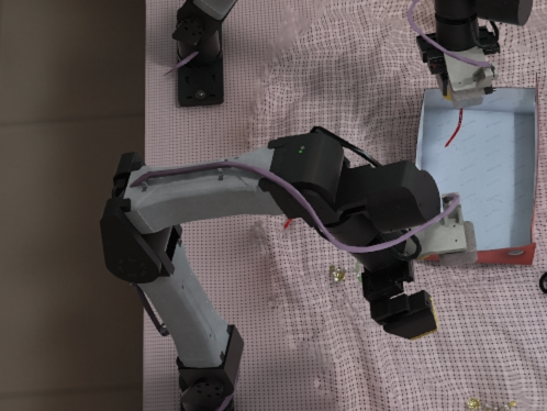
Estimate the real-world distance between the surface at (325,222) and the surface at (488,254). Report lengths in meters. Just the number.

0.57

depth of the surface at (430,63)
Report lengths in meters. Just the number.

2.22

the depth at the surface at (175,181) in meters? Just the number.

1.79

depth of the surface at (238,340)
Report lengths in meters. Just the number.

2.08

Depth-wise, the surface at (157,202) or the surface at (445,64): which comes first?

surface at (157,202)

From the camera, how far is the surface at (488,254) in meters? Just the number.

2.26

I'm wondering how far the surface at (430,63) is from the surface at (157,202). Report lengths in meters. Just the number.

0.58

